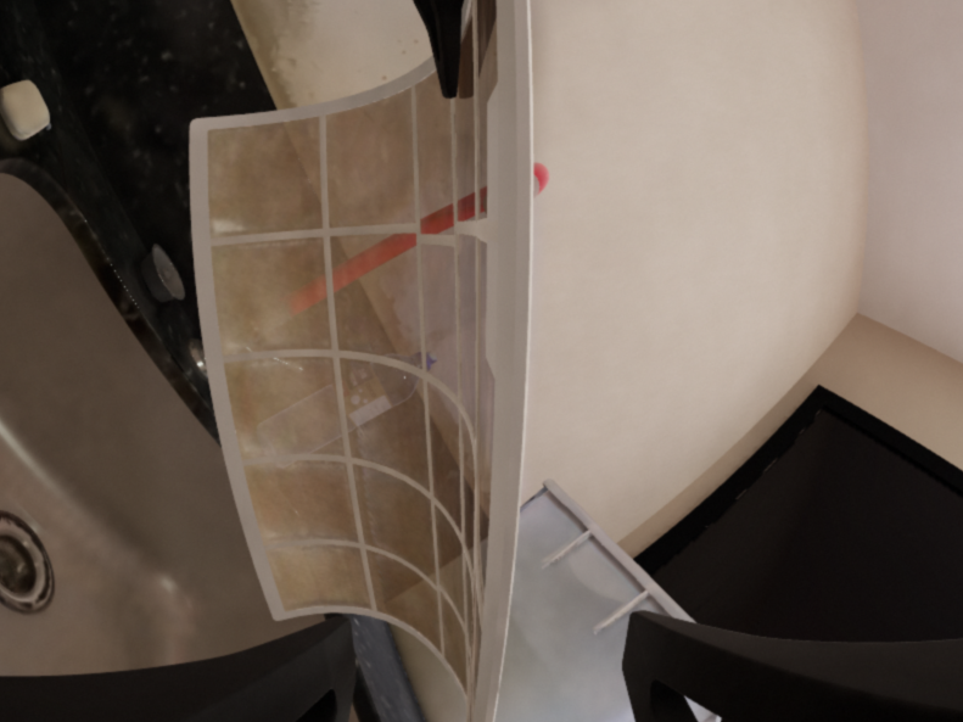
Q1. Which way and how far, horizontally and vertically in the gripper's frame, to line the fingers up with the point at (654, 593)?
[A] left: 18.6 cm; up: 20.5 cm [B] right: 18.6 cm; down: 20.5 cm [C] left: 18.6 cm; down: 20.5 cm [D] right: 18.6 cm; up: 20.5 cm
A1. [B]

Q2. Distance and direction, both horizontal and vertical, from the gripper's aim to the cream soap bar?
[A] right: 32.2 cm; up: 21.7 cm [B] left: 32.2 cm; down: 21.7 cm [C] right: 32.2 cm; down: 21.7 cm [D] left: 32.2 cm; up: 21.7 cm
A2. [D]

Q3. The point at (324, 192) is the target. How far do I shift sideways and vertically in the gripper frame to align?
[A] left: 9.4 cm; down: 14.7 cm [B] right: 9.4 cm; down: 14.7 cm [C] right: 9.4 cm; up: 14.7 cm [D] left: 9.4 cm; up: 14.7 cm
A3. [D]

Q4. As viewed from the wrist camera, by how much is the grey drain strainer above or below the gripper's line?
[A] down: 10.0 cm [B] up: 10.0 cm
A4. [B]

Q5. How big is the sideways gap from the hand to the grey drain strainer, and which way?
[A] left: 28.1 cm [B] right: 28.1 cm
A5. [A]

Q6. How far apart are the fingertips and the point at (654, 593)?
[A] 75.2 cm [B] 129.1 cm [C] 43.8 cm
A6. [C]

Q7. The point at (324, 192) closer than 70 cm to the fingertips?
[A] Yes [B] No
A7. [A]

